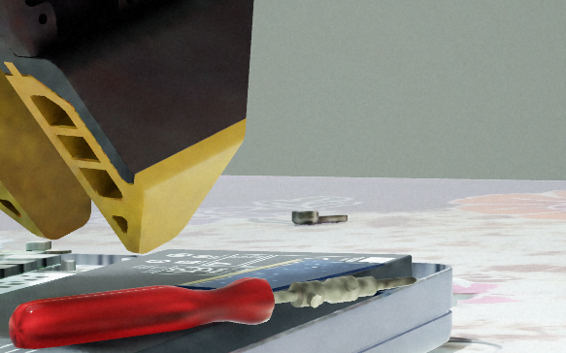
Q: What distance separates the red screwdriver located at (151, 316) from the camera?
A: Roughly 0.58 m.
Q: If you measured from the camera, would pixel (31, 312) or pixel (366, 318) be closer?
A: Pixel (31, 312).
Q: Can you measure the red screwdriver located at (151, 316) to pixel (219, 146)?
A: Roughly 0.05 m.
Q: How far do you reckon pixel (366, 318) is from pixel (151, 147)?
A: Roughly 0.15 m.
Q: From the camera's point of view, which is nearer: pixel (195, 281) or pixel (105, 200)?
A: Pixel (105, 200).
